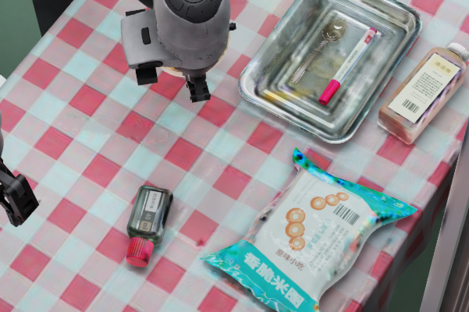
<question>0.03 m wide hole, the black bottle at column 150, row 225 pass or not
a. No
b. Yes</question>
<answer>a</answer>
